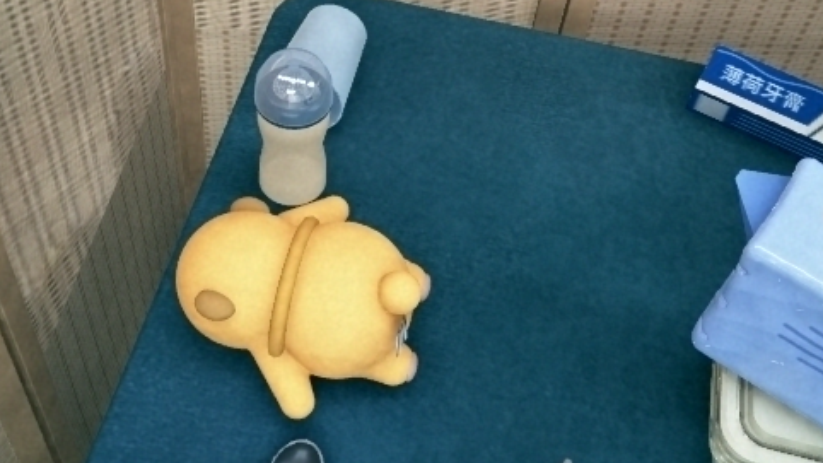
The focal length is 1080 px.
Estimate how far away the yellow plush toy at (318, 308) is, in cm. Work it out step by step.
Actual size ≈ 17.2 cm
Endpoints: (222, 215), (397, 384)
Size in the image = √((397 − 222)² + (384 − 215)²) = 243 px
Distance = focal length × actual size / size in the image = 1080 × 17.2 / 243 = 76.4 cm
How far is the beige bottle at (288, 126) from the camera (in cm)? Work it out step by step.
Actual size ≈ 5.3 cm
Endpoints: (257, 126), (327, 126)
Size in the image = 327 − 257 = 70 px
Distance = focal length × actual size / size in the image = 1080 × 5.3 / 70 = 81.8 cm
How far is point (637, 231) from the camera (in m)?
0.893
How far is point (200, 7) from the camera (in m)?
1.221
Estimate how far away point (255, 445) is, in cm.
75.5
